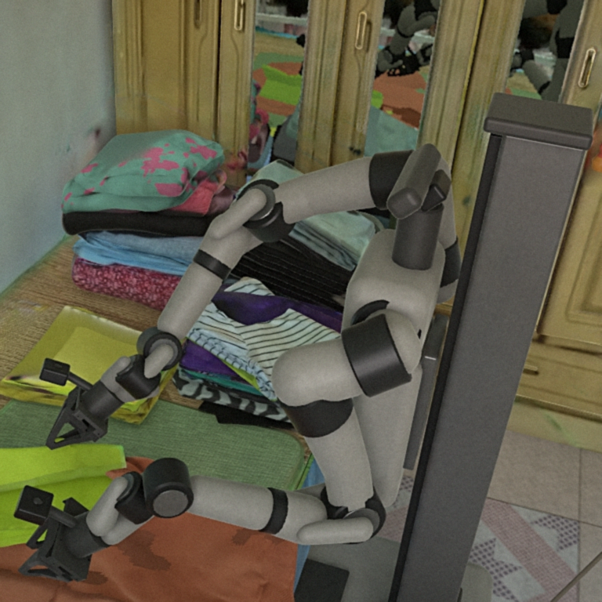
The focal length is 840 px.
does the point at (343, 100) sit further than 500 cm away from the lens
no
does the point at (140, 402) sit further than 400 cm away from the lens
no
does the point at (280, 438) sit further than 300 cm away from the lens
no
